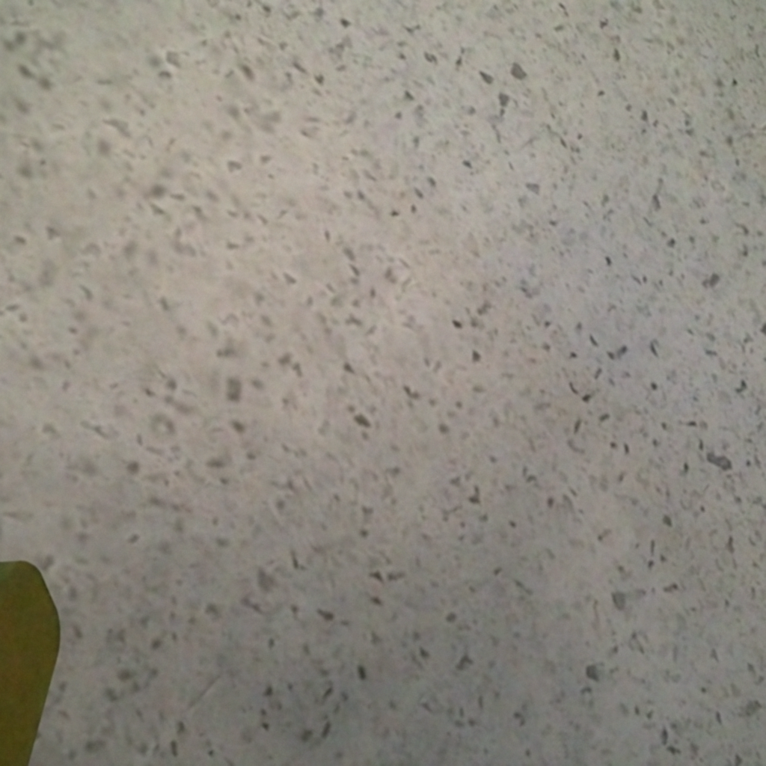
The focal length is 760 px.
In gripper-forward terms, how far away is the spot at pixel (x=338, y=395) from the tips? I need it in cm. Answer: Estimated 7.1 cm.
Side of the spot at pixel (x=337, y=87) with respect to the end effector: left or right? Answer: Left.
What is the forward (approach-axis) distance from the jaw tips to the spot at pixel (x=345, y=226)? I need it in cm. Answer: About 9.6 cm.
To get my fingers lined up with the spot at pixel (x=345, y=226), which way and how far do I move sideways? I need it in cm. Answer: Just about 1.3 cm left.
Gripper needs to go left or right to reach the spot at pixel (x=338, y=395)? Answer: Left, that's it.
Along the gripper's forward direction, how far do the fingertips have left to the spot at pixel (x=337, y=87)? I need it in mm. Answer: It's 116 mm.
